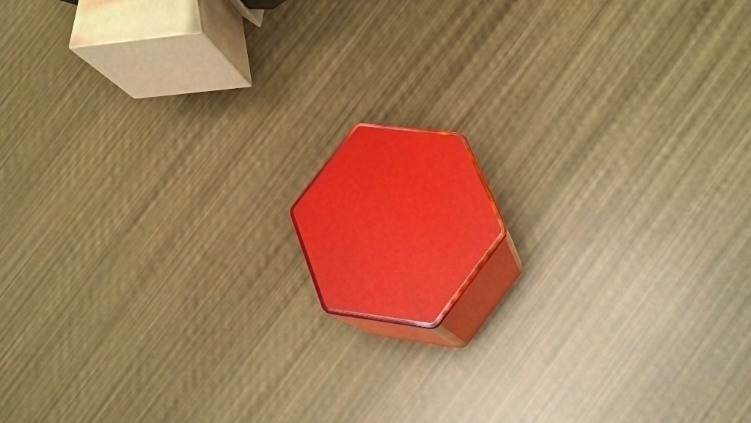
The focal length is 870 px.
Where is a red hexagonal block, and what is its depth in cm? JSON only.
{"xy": [433, 255], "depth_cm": 16.8}
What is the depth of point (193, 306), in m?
0.22
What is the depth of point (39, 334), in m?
0.23
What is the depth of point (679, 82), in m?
0.21
